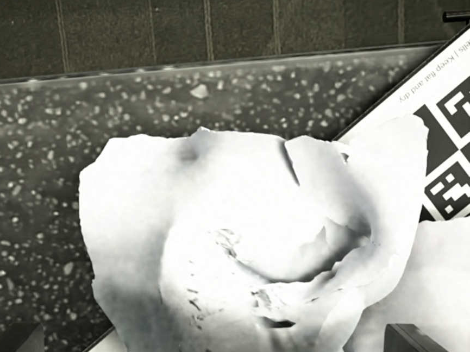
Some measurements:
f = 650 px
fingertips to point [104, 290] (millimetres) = 46
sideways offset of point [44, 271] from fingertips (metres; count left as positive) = 0.058
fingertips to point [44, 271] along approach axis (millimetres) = 60
